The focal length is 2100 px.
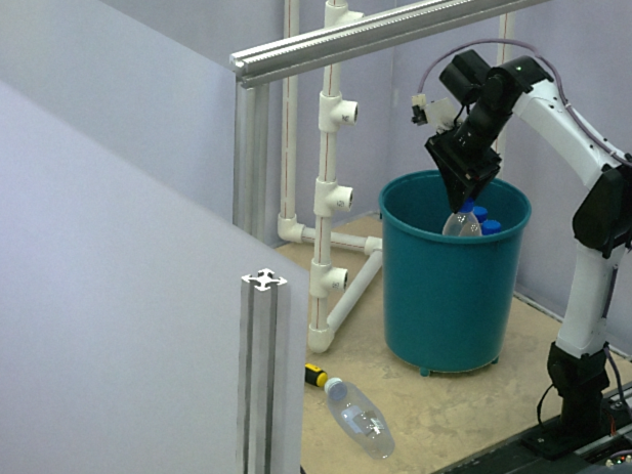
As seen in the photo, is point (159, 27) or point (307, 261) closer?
point (159, 27)

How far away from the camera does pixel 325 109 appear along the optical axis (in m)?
3.25

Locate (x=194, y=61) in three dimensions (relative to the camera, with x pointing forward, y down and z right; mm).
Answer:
(2216, -184, -128)

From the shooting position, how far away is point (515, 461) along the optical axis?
3.21m

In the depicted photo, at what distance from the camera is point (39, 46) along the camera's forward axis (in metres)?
2.46

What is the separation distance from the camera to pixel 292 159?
147.45 inches

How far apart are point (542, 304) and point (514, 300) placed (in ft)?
0.21

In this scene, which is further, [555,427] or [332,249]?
[332,249]

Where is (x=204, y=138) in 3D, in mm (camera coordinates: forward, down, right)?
(2240, -105, -119)

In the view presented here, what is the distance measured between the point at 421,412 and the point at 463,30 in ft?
2.44

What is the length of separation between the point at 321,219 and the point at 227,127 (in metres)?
1.15

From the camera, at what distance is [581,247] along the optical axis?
3.12 m

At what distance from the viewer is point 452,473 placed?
317.6cm

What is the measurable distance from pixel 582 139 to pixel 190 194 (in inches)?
37.35

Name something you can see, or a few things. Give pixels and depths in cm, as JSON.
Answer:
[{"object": "teal bin", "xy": [447, 286], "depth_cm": 332.5}, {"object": "clear plastic bottle", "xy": [371, 433], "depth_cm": 319.6}]

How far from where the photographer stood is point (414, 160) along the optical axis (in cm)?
390.0

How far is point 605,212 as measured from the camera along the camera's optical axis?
305.1 centimetres

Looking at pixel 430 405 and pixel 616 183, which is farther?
pixel 430 405
